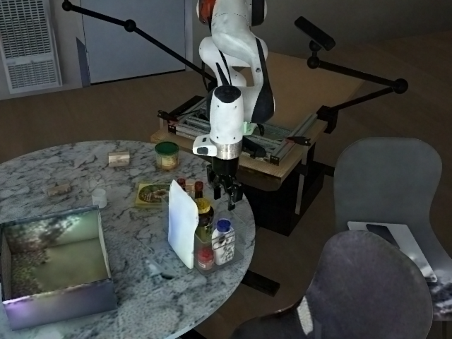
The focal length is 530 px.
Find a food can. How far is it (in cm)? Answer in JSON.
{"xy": [170, 146], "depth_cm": 194.2}
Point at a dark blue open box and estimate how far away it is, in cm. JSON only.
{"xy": [73, 244], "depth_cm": 158.1}
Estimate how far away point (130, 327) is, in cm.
133.3
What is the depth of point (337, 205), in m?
2.15
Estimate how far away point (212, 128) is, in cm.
135.7
